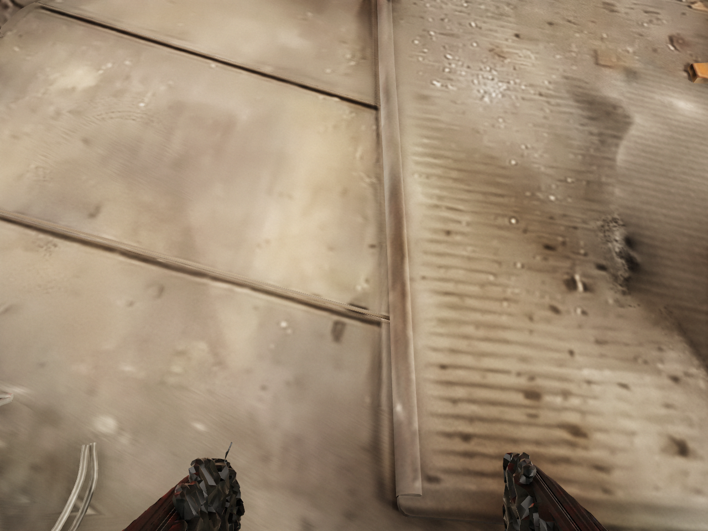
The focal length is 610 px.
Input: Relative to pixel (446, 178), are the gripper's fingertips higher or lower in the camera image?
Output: lower
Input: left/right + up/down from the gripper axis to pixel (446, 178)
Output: 3.7 cm right, then 1.7 cm down
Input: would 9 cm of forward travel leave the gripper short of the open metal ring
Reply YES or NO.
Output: NO
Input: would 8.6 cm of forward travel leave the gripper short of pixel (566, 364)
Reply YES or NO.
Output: YES
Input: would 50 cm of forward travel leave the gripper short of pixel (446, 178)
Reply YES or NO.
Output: NO
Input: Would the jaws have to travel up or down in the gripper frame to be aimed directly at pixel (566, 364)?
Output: down
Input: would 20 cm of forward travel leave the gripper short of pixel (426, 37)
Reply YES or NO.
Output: YES
